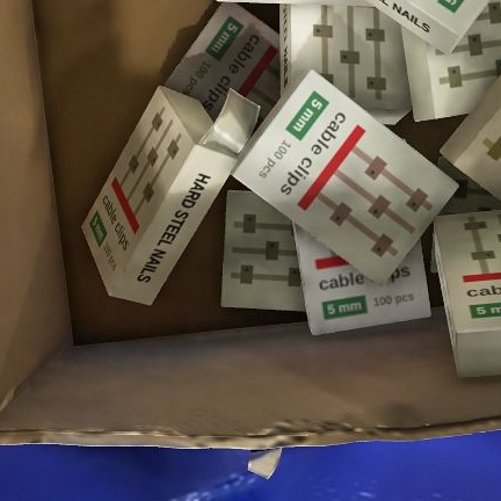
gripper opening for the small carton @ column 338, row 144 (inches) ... 2.4
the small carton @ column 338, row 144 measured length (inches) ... 3.7
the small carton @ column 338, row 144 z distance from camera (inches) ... 18.2
